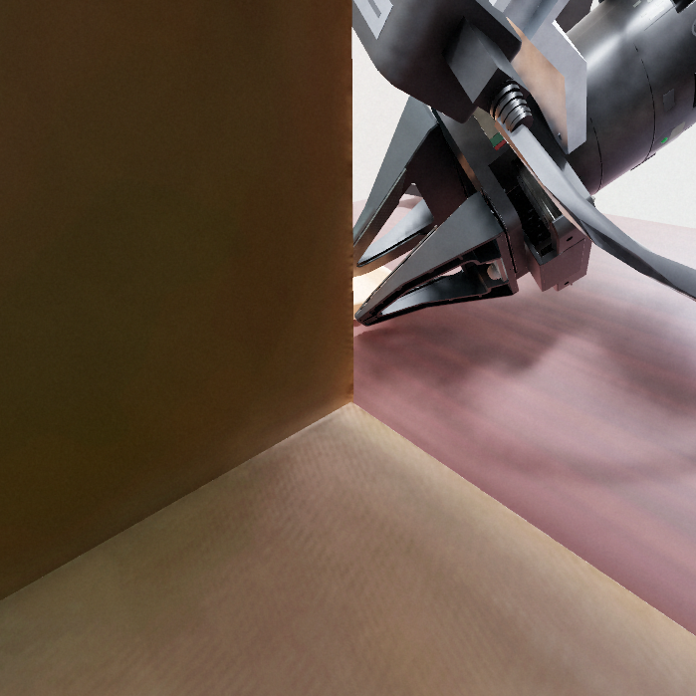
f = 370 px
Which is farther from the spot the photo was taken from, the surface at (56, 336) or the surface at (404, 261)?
the surface at (404, 261)
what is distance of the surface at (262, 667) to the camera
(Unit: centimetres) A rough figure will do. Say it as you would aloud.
six centimetres
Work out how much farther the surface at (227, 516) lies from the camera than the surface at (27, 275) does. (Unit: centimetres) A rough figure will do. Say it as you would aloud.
three centimetres
